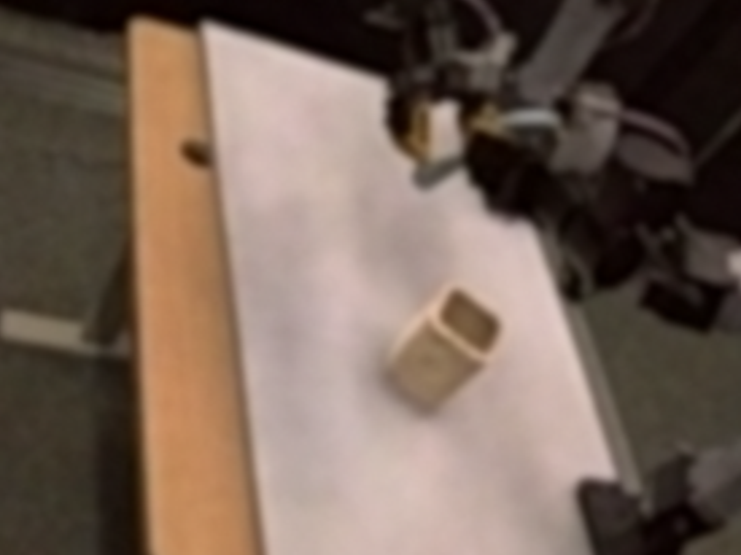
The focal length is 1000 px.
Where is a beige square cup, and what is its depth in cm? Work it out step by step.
Position in the image: (429, 378)
Edge pixels: (405, 393), (485, 304)
Size in the image = √((485 - 405)² + (393 - 304)²) = 120 px
True size ≈ 12.8 cm
Depth = focal length · true size / size in the image = 1000 · 12.8 / 120 = 106.7 cm
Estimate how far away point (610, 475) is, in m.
1.146
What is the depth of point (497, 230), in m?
1.343
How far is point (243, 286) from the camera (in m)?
1.060
